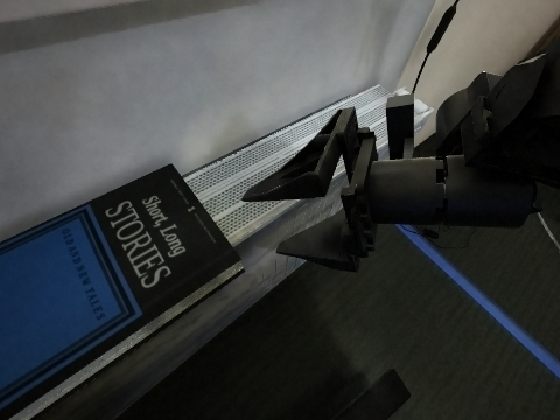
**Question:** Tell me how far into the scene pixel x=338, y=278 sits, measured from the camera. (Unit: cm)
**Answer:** 80.3 cm

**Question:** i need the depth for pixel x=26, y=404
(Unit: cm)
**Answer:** 18.0 cm

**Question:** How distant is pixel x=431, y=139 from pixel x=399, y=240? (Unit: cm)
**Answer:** 64.5 cm

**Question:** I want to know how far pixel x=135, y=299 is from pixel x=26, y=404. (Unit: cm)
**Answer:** 8.0 cm

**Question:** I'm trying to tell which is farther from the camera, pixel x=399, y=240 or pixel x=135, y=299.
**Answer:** Pixel x=399, y=240

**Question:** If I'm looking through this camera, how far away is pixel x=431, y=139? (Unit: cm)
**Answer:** 115.0 cm

